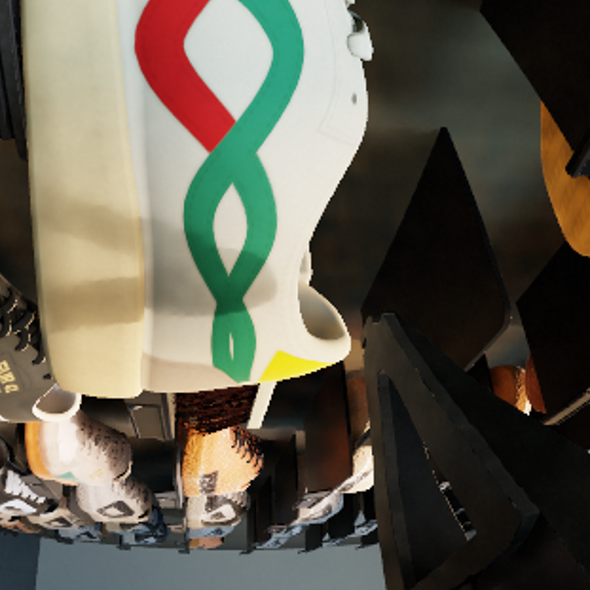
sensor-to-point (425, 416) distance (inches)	3.5
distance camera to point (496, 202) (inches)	15.0
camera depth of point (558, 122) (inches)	7.8
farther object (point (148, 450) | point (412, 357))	point (148, 450)
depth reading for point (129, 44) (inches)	3.9
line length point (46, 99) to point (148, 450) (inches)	34.1
